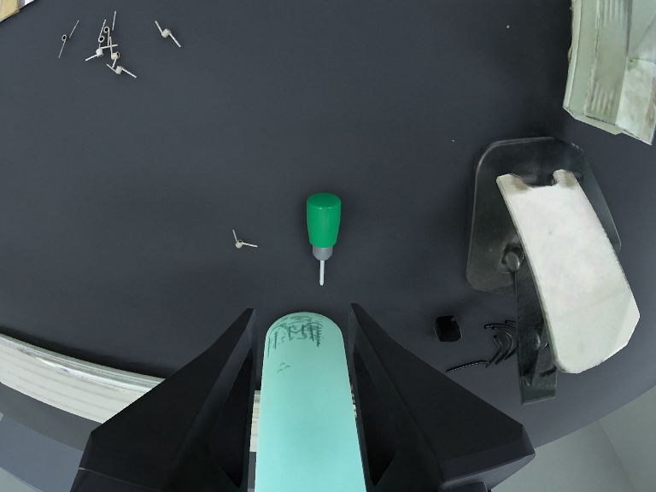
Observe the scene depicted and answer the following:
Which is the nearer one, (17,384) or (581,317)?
(581,317)

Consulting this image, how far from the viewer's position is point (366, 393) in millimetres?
91

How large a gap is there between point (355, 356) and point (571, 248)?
0.118 metres

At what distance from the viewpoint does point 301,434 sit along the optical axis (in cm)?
13.6

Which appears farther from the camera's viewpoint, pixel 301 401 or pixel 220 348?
pixel 301 401

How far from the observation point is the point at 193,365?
0.218ft

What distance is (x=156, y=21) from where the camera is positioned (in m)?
0.114

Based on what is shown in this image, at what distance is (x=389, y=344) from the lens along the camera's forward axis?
0.248 ft

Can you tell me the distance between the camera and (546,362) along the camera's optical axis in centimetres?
14.3

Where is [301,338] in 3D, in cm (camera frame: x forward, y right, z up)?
(19.4, -1.7, -6.1)

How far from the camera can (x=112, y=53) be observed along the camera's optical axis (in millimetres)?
117

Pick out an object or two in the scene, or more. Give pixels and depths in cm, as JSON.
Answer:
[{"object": "teal water bottle", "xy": [304, 421], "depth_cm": 14.2}]

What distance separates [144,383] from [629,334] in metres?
0.345

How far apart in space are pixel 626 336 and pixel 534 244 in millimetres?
65

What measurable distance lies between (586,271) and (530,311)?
7.6cm

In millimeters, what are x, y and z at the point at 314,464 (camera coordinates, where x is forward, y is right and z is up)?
(121, -6, -104)

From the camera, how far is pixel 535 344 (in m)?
0.151
